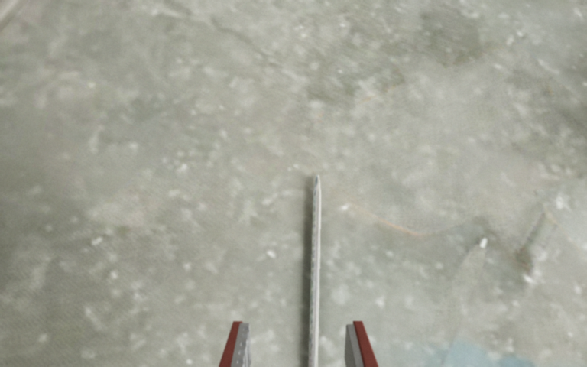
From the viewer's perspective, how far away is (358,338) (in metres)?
0.13

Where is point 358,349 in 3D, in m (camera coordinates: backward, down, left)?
(-0.126, 0.062, -0.025)

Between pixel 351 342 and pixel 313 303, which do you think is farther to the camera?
pixel 313 303

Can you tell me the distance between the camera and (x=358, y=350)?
0.412 feet

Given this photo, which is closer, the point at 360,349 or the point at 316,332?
the point at 360,349

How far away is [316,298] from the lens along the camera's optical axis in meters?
0.21

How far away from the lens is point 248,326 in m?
0.14

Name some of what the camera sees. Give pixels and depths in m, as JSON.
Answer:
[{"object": "thin metal rod", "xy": [316, 211], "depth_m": 0.226}]

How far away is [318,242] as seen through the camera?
0.22 m

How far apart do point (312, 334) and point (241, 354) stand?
0.09 metres

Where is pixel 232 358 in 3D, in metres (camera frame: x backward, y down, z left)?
(-0.121, 0.063, 0.022)

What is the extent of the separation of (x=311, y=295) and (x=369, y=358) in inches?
3.64

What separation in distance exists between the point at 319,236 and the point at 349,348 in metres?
0.10

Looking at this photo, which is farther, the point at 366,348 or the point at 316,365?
the point at 316,365

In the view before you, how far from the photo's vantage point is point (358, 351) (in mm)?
125

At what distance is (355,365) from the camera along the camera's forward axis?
12.0 cm

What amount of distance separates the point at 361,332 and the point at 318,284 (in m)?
0.08

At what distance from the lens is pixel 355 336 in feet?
0.43
